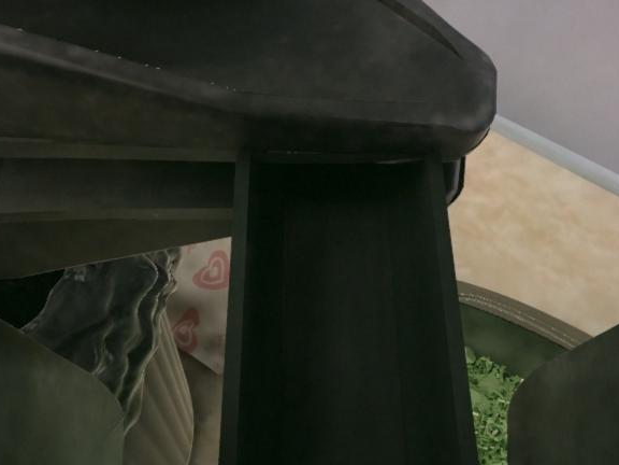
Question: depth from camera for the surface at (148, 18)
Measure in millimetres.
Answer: 67 mm

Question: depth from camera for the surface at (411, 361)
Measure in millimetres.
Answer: 63 mm

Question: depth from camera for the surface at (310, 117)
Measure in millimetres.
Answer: 60 mm

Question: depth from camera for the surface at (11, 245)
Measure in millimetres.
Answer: 89 mm

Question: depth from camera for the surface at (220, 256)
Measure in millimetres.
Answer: 448 mm

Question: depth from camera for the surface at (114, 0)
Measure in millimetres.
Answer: 68 mm

